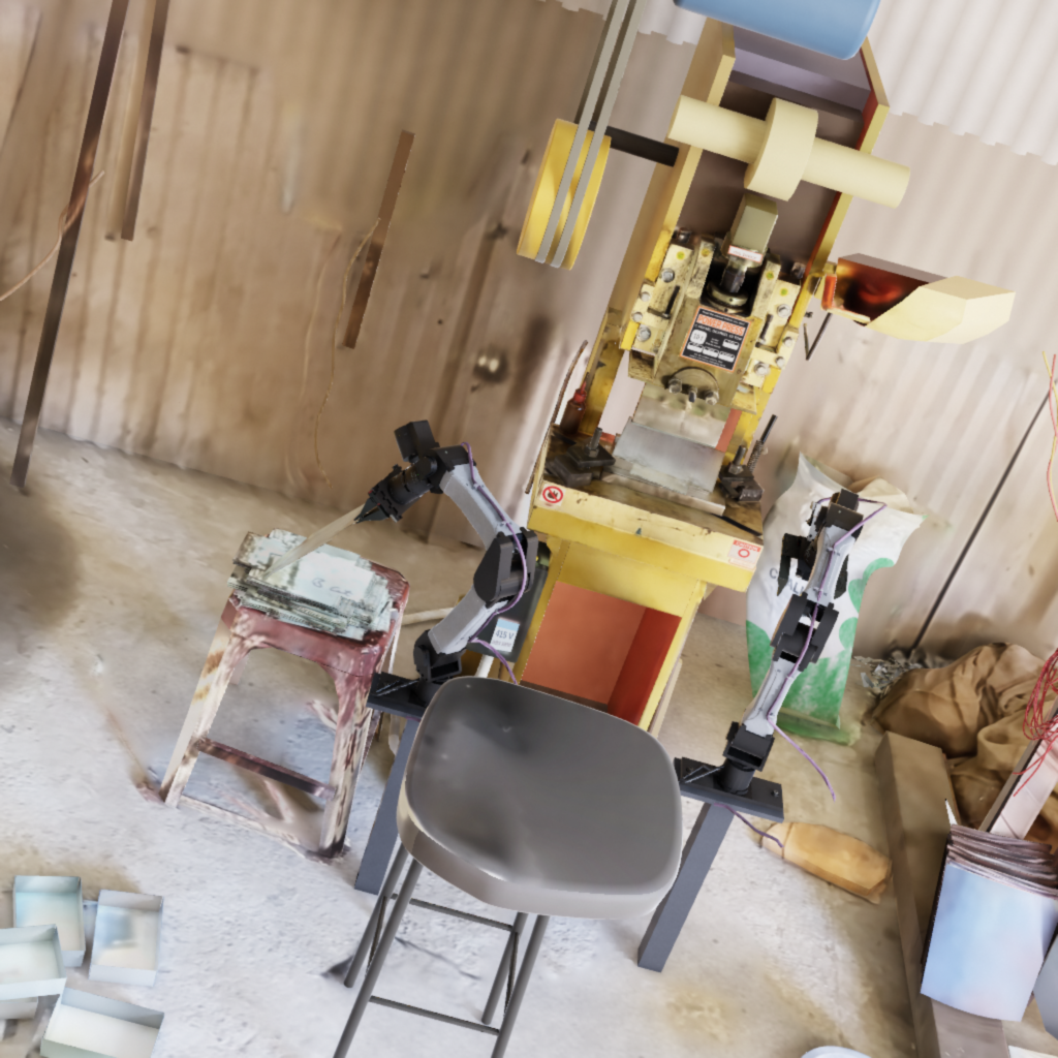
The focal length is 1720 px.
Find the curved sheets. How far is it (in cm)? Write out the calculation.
Pixel: (991, 914)
Opposite edges: (962, 1010), (1005, 883)
Size in the image = sqrt((1005 - 962)**2 + (1010 - 883)**2) = 134 px
Physical size ~ 28.4 cm
Depth = focal length * physical size / size in the image = 1720 * 28.4 / 134 = 364.5 cm
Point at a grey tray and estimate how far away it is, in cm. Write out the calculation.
Pixel: (142, 913)
Opposite edges: (94, 934), (159, 941)
Size in the image = sqrt((159 - 94)**2 + (941 - 934)**2) = 65 px
Physical size ~ 12.5 cm
Depth = focal length * physical size / size in the image = 1720 * 12.5 / 65 = 330.8 cm
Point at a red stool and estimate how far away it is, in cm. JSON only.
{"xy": [227, 653], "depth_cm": 347.4}
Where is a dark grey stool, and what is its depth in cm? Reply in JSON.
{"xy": [490, 796], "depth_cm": 280.1}
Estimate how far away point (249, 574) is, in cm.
345.1
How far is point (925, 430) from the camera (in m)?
4.48
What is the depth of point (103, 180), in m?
4.29
